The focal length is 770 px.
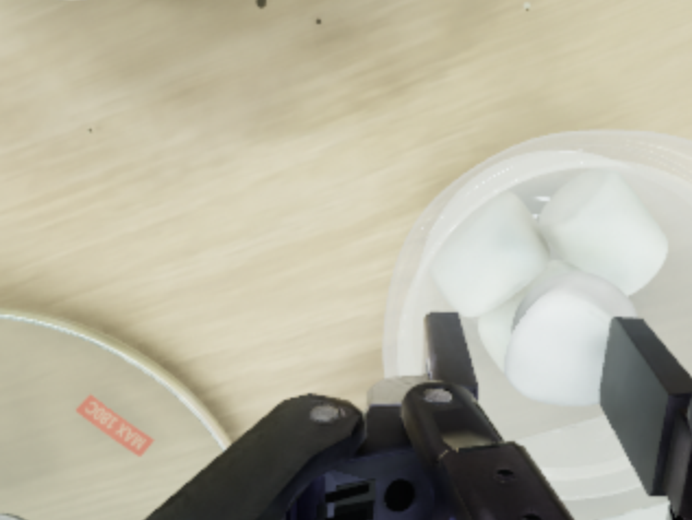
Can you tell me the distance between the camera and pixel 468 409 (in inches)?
4.57

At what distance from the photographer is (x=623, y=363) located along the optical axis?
0.153m

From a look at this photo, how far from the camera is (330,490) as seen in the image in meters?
0.113

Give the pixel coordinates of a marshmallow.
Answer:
(629, 243)

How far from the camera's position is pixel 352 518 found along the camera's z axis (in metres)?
0.115
